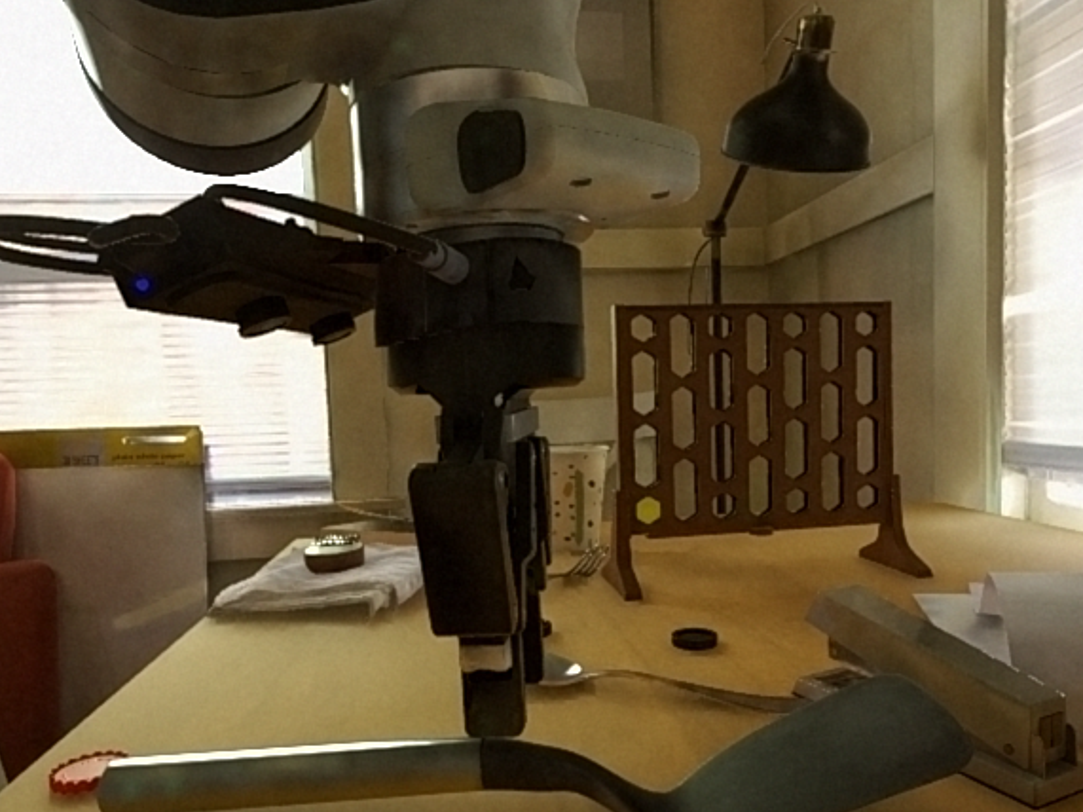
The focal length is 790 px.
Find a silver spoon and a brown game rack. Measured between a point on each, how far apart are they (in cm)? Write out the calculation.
Silver spoon: pixel (776, 704), depth ≈ 41.6 cm
Brown game rack: pixel (888, 482), depth ≈ 72.2 cm
Gap in the image plane ≈ 21.0 cm
Depth gap = 72.2 − 41.6 = 30.6 cm
Distance = √(gap in the image plane² + depth gap²) = √(21.0² + 30.6²) = 37.1 cm
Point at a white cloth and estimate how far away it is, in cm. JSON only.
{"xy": [387, 568], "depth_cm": 67.8}
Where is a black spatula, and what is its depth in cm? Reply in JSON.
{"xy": [799, 763], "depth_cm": 29.7}
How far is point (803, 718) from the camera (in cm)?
33.3
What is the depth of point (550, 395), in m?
1.77
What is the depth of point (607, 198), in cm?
24.4
